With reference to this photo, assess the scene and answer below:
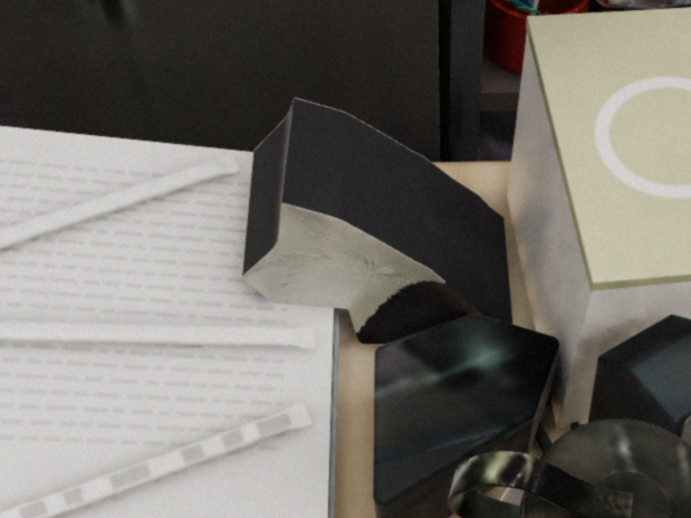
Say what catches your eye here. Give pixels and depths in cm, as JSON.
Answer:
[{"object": "black box", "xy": [441, 416], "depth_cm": 51.4}, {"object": "curved block", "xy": [426, 252], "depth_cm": 55.5}]

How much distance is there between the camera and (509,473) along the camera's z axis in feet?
1.066

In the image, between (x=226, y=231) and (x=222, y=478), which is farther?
(x=226, y=231)

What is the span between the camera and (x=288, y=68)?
0.968 metres

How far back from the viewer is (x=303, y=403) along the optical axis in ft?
1.799

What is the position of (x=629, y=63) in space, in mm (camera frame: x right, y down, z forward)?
(144, -100, 519)

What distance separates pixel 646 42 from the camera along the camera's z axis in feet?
1.728

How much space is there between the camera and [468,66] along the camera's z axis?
98.9 centimetres

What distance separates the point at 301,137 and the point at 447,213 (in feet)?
0.329

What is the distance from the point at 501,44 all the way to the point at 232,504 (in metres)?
0.614

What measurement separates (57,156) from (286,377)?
18.4cm

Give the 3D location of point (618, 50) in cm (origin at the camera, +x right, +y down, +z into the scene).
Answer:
(14.0, -10.7, 52.4)

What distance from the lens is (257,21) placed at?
919 millimetres

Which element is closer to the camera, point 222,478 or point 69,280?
point 222,478

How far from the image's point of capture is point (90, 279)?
574mm

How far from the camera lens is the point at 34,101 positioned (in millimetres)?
973

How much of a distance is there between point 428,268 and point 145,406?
0.515 ft
